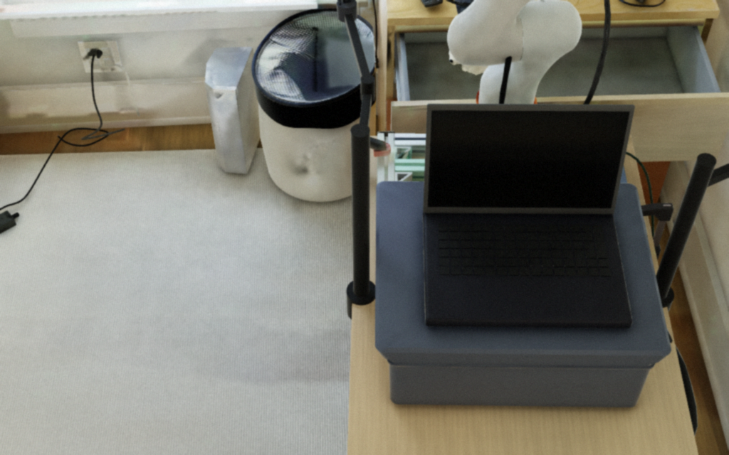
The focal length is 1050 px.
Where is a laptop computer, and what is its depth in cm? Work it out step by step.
Position in the image: (505, 263)
Endpoints: (527, 327), (529, 103)
Apparent size = √((529 − 527)² + (327 − 103)²) = 224 px
True size ≈ 37.8 cm
Distance = focal length × true size / apparent size = 1050 × 37.8 / 224 = 177.2 cm
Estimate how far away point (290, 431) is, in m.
2.688
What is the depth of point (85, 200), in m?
3.194
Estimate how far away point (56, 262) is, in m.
3.040
